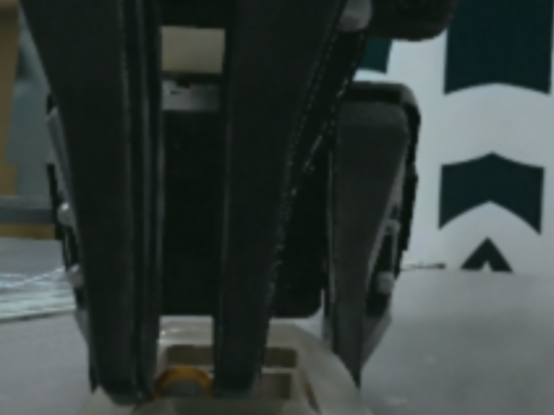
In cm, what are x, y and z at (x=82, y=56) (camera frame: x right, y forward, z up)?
(-2.3, 12.2, 1.8)

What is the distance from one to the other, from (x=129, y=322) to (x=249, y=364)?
1.5 cm

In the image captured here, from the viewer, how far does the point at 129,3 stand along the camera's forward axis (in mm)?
123

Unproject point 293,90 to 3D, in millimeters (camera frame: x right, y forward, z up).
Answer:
(2, 122, 14)

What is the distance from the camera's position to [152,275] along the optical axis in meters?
0.14

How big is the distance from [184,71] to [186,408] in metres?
0.17

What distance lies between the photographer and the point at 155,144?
15.6 centimetres

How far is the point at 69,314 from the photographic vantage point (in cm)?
44.7

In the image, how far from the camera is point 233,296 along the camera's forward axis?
4.81 inches

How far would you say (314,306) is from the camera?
297mm

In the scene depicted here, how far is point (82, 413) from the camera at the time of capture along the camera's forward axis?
0.15 m

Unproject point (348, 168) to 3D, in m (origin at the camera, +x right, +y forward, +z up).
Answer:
(0.018, 0.250, 0.010)

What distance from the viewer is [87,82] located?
12.3cm

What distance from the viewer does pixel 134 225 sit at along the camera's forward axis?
0.404 feet
